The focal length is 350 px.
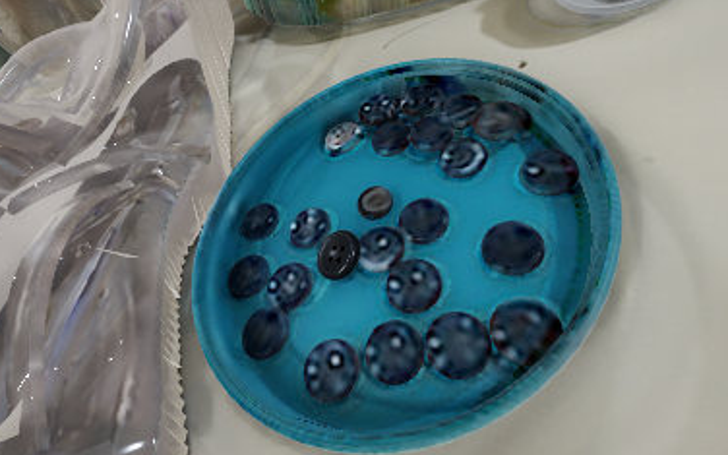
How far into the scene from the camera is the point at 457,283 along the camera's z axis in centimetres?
7.9

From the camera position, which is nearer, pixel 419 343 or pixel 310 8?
pixel 419 343

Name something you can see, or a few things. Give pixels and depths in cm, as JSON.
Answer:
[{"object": "black button", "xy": [463, 341], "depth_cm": 7.0}, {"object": "teal round lid", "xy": [310, 173], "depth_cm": 11.6}]

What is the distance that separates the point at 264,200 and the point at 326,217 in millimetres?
30

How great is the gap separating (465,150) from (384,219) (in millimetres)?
29

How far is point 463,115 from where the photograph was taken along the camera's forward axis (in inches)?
3.94

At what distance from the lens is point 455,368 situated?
2.66 inches

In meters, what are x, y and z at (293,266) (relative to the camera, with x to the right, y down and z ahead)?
(-0.019, 0.010, 0.095)

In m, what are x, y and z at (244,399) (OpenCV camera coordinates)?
(-0.023, 0.033, 0.070)

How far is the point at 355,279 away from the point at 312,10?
5.68 inches

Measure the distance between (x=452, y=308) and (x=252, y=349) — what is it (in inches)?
1.93

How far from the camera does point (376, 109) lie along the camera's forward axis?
4.38 inches

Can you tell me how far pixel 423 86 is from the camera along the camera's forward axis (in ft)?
0.35

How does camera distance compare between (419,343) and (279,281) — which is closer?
(419,343)

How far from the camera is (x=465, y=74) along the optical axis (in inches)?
3.85

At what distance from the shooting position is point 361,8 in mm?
156

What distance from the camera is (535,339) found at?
0.07m
